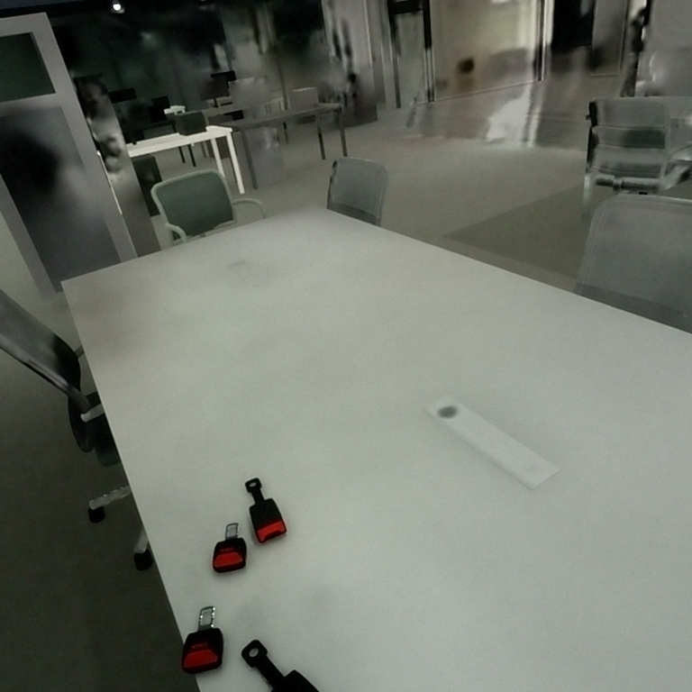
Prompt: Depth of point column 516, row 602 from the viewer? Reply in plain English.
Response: Point column 516, row 602 appears at a camera distance of 72.3 centimetres.

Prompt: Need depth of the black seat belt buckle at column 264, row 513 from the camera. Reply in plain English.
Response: Seen from the camera, the black seat belt buckle at column 264, row 513 lies at a depth of 88.5 centimetres.

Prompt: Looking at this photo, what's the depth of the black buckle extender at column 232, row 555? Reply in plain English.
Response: The estimated depth of the black buckle extender at column 232, row 555 from the camera is 82.3 centimetres.

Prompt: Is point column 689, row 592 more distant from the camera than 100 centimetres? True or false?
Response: false

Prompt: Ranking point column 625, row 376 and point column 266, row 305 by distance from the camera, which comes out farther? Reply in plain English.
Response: Comparing how far point column 625, row 376 and point column 266, row 305 are from the camera, the farther is point column 266, row 305.

